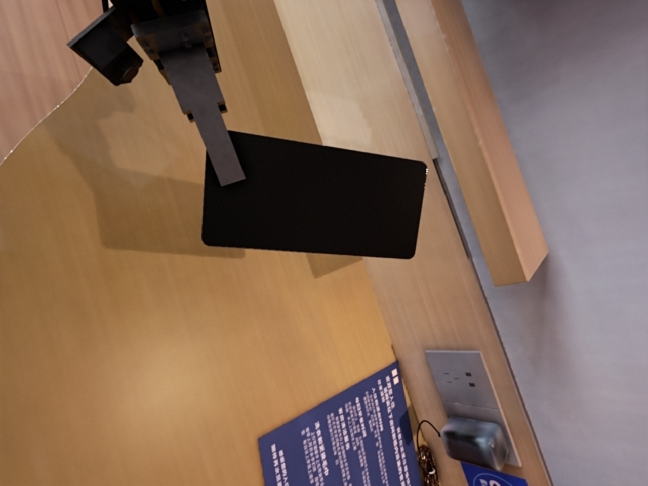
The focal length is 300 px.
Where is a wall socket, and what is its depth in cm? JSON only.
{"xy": [464, 396], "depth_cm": 44.8}
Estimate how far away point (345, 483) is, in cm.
39.3
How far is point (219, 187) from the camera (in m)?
0.20
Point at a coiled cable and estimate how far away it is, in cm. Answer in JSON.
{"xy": [428, 464], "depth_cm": 49.7}
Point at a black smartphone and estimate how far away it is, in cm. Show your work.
Location: (300, 216)
Opposite edges: (203, 187), (422, 201)
Size in pixels = √((422 − 203)² + (201 − 187)²) = 219 px
Real size ≈ 16.0 cm
Depth = focal length × real size ÷ size in pixels = 300 × 16.0 ÷ 219 = 21.9 cm
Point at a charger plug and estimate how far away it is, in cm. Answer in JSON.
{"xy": [473, 445], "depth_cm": 40.4}
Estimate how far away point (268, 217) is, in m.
0.20
